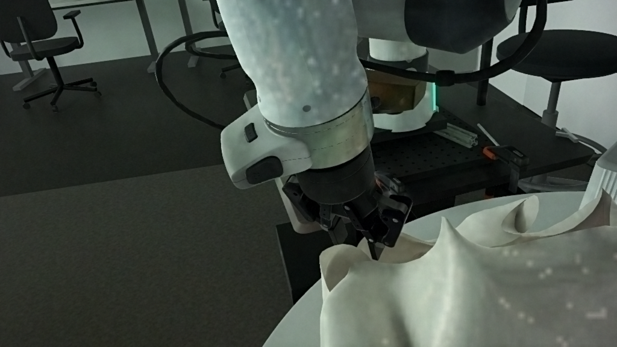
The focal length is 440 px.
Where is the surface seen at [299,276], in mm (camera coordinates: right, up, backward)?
(-30, -327, -1391)

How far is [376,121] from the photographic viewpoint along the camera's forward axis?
34.97 inches

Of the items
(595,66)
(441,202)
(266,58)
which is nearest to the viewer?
(266,58)

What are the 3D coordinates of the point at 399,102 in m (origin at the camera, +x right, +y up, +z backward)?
(0.081, 0.063, -0.391)

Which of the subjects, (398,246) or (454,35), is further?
(398,246)

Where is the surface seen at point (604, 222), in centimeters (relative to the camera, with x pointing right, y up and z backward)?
(29.1, -4.8, -43.0)

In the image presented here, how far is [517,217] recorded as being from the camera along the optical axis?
1.591ft

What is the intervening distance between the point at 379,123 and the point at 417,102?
1.598 ft

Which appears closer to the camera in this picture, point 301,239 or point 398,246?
point 398,246

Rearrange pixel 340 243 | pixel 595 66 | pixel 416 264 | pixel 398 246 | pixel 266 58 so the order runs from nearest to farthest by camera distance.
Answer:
pixel 266 58, pixel 416 264, pixel 340 243, pixel 398 246, pixel 595 66

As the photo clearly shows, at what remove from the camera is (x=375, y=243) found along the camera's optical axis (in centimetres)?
45.9

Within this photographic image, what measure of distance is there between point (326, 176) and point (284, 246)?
1188 mm

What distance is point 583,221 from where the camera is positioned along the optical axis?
452mm

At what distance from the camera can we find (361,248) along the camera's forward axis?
20.69 inches

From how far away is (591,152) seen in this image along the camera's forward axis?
2.801 feet

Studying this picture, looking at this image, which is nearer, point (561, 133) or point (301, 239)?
point (561, 133)

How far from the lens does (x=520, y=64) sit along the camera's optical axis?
1448 millimetres

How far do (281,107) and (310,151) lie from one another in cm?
4.3

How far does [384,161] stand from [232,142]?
0.553 metres

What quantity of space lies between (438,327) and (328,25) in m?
0.218

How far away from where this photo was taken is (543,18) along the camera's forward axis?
312 mm

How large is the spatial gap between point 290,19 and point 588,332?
0.948ft

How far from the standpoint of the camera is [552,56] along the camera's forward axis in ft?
4.616
